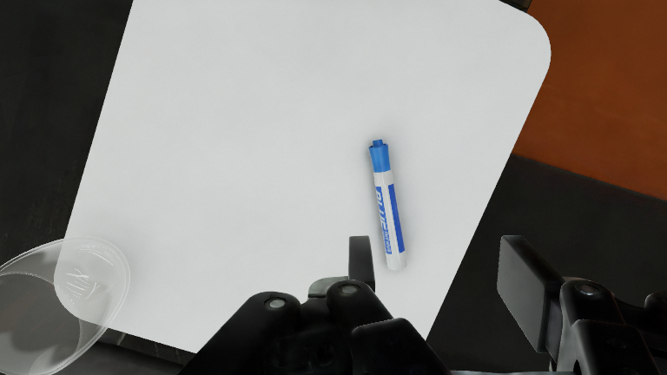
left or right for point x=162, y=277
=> left
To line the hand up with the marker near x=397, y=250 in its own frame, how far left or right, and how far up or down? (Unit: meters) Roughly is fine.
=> right 0.02 meters, then down 0.10 meters
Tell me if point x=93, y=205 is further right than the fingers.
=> no
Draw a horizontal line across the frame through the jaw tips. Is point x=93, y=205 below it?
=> no
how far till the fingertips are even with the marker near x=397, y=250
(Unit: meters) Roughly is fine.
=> 0.24 meters
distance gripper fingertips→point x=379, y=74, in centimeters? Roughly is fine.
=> 27 centimeters
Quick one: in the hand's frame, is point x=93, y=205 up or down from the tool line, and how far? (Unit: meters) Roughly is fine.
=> down 0.06 meters
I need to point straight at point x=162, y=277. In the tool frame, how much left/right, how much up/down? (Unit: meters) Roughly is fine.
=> left 0.20 meters, then down 0.13 meters
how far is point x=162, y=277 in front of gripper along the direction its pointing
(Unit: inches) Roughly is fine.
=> 9 inches
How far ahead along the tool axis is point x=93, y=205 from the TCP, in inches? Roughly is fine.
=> 10 inches
